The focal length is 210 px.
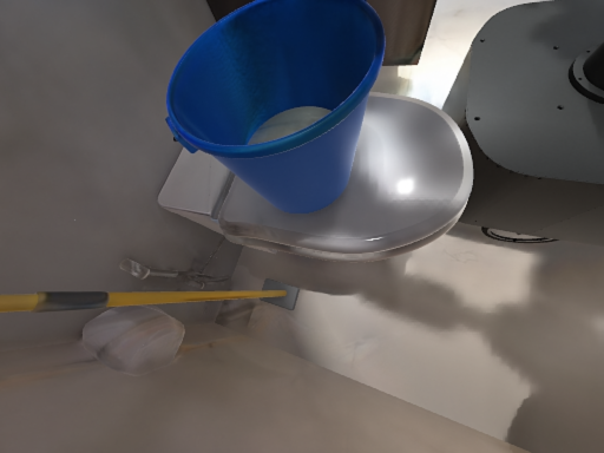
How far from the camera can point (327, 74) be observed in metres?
0.35

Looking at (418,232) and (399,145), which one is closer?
(418,232)

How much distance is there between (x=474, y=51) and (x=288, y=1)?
59.5cm

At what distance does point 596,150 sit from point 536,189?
113 mm

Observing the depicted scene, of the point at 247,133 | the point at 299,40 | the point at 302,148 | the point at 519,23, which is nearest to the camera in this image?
the point at 302,148

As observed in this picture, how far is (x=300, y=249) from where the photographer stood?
45.5 cm

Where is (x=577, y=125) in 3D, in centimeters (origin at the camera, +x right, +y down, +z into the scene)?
(59.1, -21.6, 44.9)

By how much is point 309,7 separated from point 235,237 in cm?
42.5

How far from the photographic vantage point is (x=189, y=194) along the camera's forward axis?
0.52m

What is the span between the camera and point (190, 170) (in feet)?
1.78

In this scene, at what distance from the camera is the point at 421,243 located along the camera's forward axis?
408 millimetres

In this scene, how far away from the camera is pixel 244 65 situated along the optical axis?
0.35m

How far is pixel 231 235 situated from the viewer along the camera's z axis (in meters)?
0.49

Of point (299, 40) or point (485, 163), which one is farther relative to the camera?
point (485, 163)

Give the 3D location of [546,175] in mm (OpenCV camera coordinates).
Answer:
(502, -105, 429)

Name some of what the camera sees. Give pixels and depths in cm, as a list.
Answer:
- yellow pole (21, 303): 24.5 cm
- blue bucket (281, 81): 38.6 cm
- toilet lid (388, 170): 42.8 cm
- white toilet (191, 194): 51.6 cm

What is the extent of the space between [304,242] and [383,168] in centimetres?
22.4

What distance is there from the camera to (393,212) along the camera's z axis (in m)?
0.40
